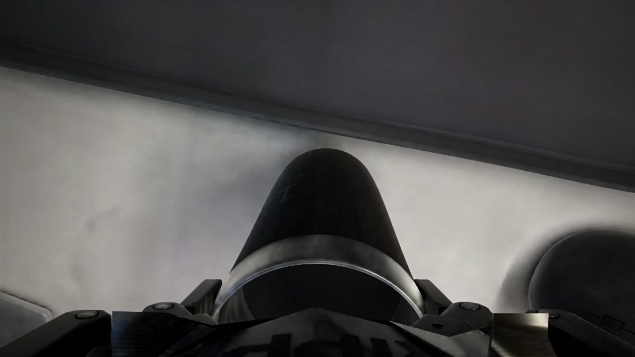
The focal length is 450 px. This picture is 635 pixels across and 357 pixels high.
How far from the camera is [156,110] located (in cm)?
27.2

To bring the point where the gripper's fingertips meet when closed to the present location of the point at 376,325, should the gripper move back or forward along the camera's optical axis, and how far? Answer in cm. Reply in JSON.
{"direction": "back", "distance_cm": 13.2}

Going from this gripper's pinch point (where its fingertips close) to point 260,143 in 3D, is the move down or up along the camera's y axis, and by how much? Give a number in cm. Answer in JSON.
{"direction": "up", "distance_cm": 6.8}

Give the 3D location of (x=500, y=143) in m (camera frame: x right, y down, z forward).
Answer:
(0.112, -0.021, 0.276)

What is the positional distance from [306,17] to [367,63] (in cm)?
4.3

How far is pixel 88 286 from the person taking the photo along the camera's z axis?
0.32 metres

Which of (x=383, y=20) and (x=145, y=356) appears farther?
(x=383, y=20)

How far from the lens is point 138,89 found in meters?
0.24

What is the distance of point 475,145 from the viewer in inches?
10.55

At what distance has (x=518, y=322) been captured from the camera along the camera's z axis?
0.163 ft

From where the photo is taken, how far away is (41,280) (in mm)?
317

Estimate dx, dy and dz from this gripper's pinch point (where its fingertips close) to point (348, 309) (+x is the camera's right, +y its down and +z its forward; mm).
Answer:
(14, 14, 32)

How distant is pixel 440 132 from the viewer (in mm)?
274

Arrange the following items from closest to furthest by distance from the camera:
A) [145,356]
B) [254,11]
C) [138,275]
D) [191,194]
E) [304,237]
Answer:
1. [145,356]
2. [304,237]
3. [254,11]
4. [191,194]
5. [138,275]

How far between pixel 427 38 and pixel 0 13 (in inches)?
9.27

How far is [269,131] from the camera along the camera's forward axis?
0.28 meters

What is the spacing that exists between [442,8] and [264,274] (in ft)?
0.56

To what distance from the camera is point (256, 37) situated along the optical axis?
0.831 ft

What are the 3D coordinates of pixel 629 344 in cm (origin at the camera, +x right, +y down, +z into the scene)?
(6.8, 3.6, 9.9)

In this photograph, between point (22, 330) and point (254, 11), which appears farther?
point (22, 330)

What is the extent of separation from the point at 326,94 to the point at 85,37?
139 mm

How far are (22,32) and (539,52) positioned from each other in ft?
0.95

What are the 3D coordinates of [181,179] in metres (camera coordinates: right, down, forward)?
(-0.087, 0.001, 0.289)

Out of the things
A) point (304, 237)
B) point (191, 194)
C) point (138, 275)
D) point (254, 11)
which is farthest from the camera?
point (138, 275)

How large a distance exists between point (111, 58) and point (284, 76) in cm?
9.8

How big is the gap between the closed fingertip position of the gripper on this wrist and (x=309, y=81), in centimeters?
13.3

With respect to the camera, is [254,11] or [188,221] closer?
[254,11]
